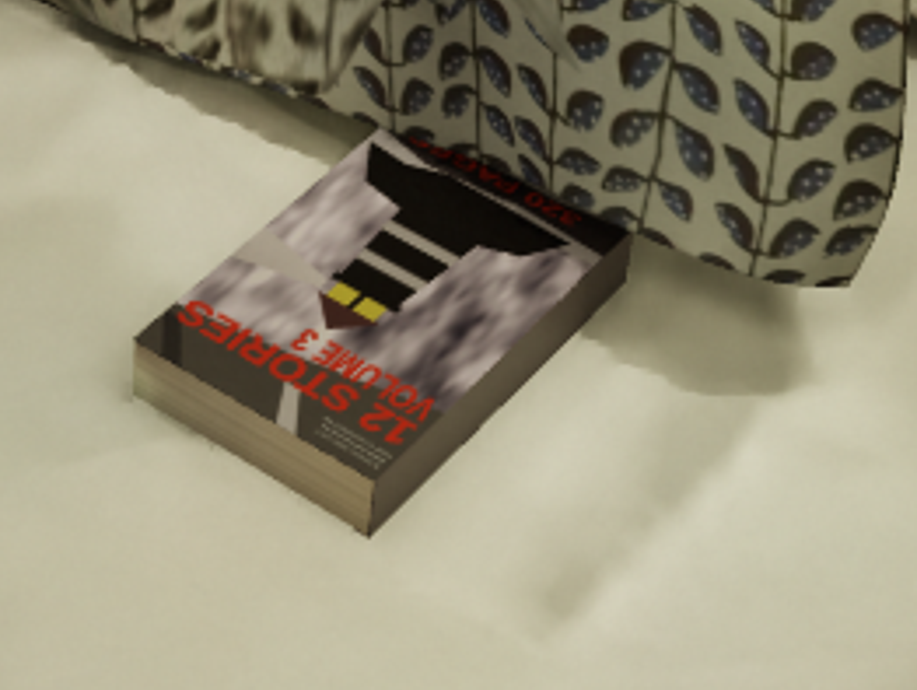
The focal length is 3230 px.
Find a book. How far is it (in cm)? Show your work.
Position in the image: (355, 355)
Opposite edges: (280, 210), (489, 419)
Apparent span = √((489 - 280)² + (419 - 210)²) = 296 px
True span ≈ 10.9 cm
Distance = focal length · true span / apparent span = 3230 · 10.9 / 296 = 118.9 cm
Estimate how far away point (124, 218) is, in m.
1.20
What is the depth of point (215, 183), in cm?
121.8
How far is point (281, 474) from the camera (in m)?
1.10
